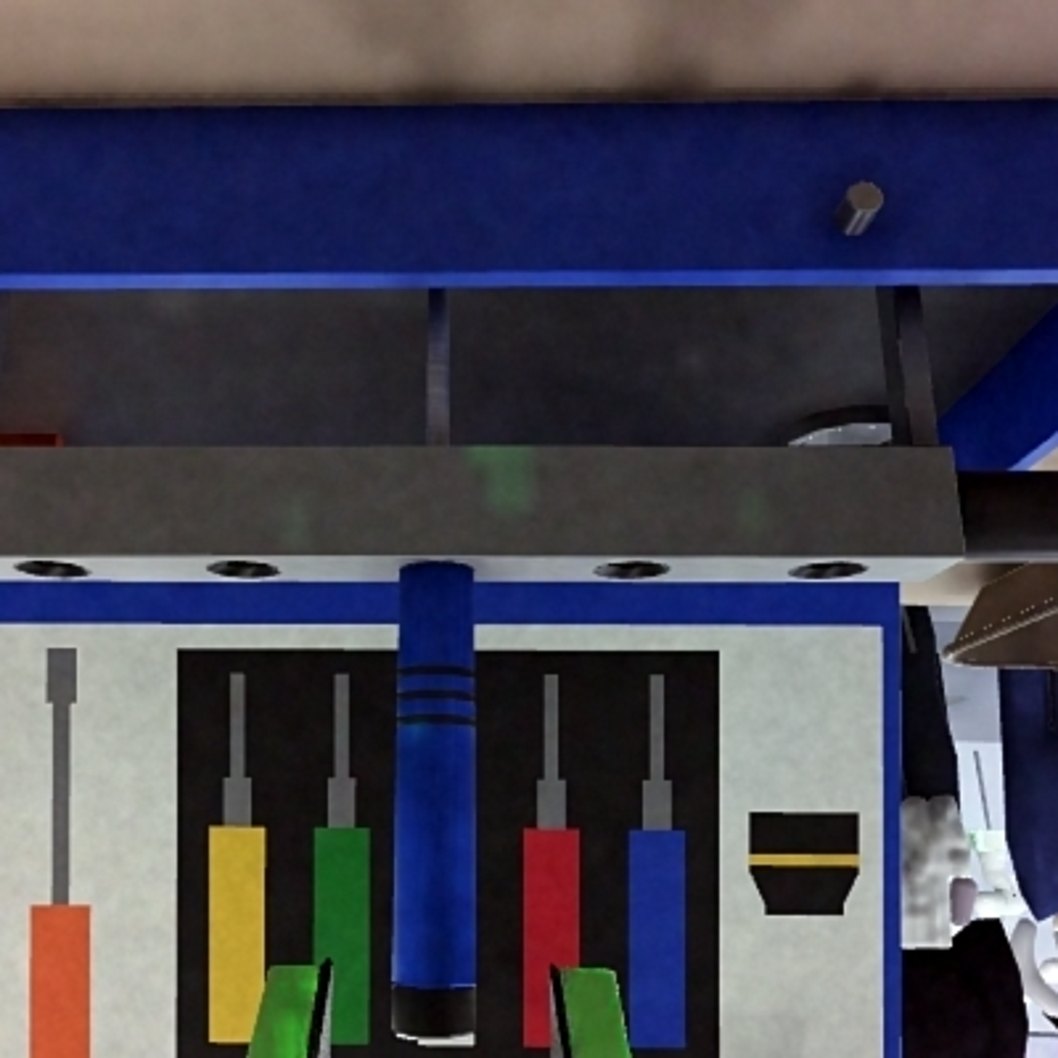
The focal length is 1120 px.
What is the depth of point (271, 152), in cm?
20.1
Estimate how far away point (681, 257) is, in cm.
19.2
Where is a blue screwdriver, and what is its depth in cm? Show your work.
Location: (445, 1014)
Edges: (433, 561), (433, 1039)
Size in pixels = 1039 - 561 = 478 px
True size ~ 7.4 cm
Depth = focal length * true size / size in pixels = 1120 * 7.4 / 478 = 17.3 cm
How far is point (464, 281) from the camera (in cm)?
19.5
